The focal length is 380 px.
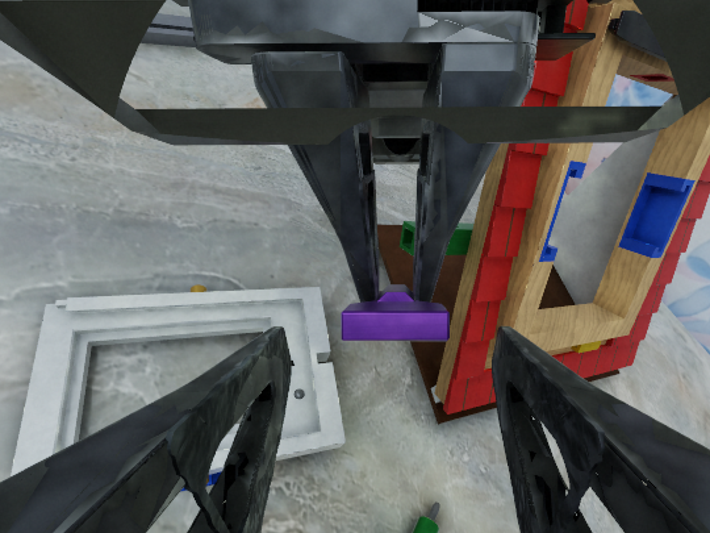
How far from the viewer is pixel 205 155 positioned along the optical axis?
0.367 meters

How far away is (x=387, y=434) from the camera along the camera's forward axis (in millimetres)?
265

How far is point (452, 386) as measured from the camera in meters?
0.257

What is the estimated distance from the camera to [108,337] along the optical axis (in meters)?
0.245

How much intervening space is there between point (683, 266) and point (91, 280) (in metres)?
0.657

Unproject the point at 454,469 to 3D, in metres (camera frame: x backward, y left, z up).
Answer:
(-0.263, -0.075, -0.151)

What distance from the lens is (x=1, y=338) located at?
0.783ft

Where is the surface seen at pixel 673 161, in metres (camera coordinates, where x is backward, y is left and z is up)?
(-0.259, -0.235, 0.076)

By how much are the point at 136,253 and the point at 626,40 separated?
32.4 cm

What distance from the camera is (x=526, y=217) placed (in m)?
0.228

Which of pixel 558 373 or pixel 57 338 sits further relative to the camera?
pixel 57 338

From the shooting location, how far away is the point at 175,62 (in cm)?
42.8

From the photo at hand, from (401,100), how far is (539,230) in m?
0.116

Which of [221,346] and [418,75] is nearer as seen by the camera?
[418,75]

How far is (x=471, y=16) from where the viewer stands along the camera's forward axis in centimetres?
7.5

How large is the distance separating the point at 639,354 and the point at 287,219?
16.39 inches

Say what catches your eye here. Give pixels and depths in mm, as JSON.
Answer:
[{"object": "sash", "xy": [317, 402], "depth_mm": 234}, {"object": "purple handle", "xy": [401, 305], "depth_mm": 104}]

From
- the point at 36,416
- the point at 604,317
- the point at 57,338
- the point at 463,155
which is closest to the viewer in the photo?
the point at 463,155
